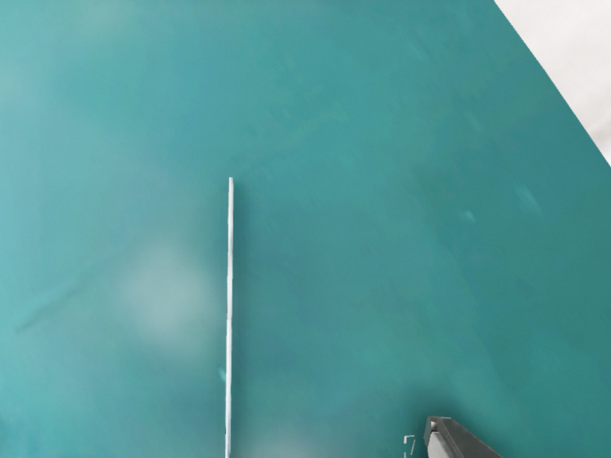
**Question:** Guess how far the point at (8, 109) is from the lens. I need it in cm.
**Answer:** 11 cm.

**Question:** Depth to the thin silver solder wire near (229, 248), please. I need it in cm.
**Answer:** 11 cm or so.

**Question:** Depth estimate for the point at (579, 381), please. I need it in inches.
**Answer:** Approximately 4 in.

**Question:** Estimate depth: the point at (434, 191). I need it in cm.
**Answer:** About 12 cm from the camera.

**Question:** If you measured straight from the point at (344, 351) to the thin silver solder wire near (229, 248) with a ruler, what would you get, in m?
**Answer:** Just about 0.03 m.

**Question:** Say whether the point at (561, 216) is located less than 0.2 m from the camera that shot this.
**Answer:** Yes

